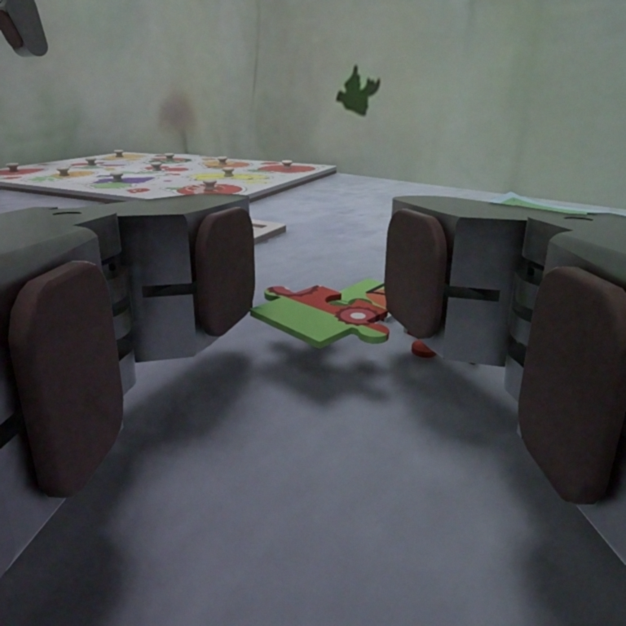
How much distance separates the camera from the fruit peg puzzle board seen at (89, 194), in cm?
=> 37.8 cm
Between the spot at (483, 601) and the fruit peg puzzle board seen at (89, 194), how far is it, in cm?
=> 38.6 cm
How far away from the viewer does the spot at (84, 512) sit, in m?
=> 0.099 m
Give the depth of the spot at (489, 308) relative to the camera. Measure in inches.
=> 4.2 in
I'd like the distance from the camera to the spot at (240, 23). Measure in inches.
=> 22.8 in
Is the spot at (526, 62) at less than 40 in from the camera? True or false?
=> True
